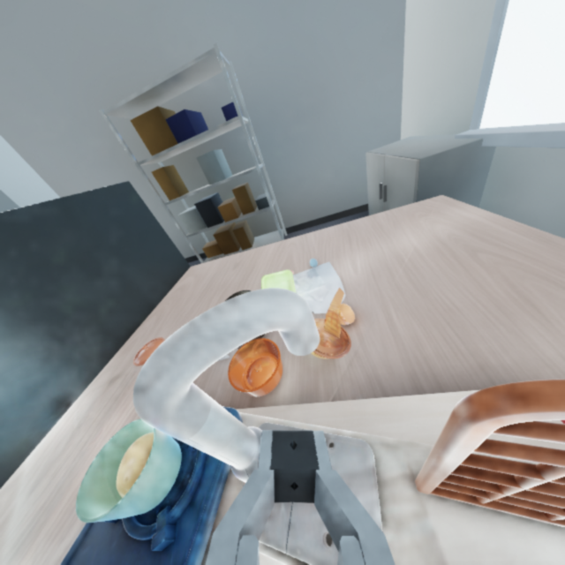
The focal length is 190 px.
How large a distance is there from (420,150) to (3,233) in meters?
1.941

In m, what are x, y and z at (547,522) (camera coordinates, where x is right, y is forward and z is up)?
(0.138, 0.097, -0.125)

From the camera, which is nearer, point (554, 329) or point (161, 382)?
point (161, 382)

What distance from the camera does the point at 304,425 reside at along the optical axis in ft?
0.552

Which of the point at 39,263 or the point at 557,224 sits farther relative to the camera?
the point at 557,224

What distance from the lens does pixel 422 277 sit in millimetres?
394

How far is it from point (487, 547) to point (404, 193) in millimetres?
1672

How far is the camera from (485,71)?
1.037 meters

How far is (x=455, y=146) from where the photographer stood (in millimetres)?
1092

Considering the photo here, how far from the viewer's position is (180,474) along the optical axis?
156 millimetres

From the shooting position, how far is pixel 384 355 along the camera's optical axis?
0.296m

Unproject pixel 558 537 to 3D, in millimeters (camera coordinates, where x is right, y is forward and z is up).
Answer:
(141, 95, -130)

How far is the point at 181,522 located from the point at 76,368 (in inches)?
20.38

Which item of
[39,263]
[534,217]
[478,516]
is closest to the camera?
[478,516]

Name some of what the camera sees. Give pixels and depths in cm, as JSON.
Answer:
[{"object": "orange bowl", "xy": [252, 352], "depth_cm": 35.9}]

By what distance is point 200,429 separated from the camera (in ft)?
0.253

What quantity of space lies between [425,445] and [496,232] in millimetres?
538

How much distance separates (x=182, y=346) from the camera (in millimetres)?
62
